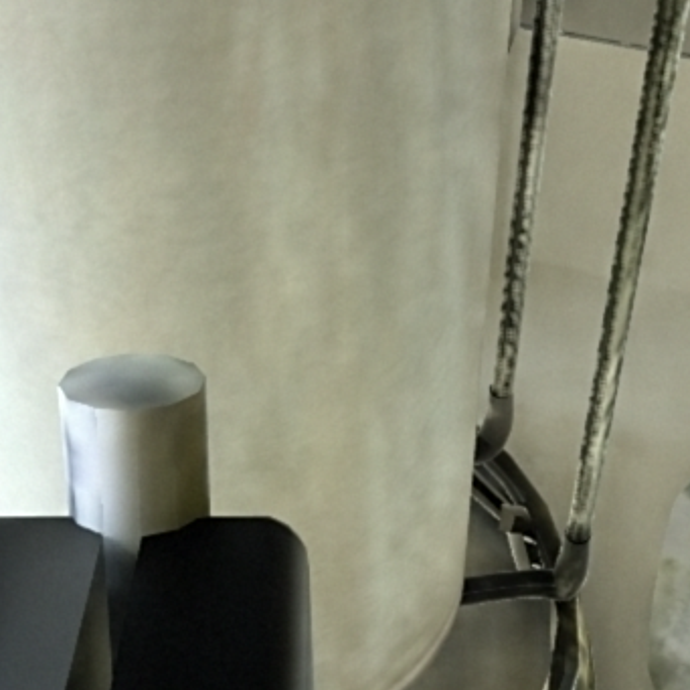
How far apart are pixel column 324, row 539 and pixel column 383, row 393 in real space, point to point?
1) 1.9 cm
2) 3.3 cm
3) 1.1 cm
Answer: 2
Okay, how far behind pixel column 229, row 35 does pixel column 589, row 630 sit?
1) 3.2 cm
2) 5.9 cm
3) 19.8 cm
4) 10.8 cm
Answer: 3
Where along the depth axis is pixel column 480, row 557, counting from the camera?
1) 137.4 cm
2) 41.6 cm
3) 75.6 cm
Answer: 2
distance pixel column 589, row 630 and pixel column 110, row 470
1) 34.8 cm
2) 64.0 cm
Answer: 1
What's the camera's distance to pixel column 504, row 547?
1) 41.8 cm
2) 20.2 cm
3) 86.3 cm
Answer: 1
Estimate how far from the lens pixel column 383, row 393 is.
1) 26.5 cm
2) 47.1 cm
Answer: 1
